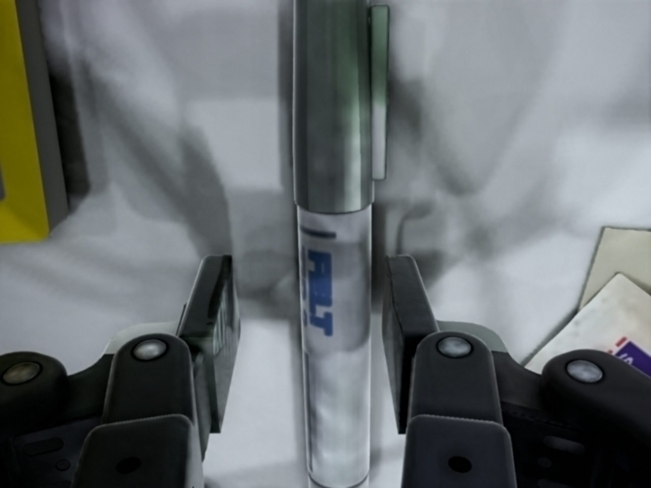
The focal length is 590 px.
To be level with point (195, 199), the gripper must still advance nine millimetres.
To line the gripper up with point (548, 257), it needs to move fifty-eight millimetres to the right.
The gap from the gripper tips to point (272, 414) is around forty-six millimetres.
Pointing the fingers straight at point (195, 199) calls for a shift of twenty-eight millimetres to the left and twenty millimetres up.
The gripper's remaining advance to be level with point (548, 257) is eight millimetres.
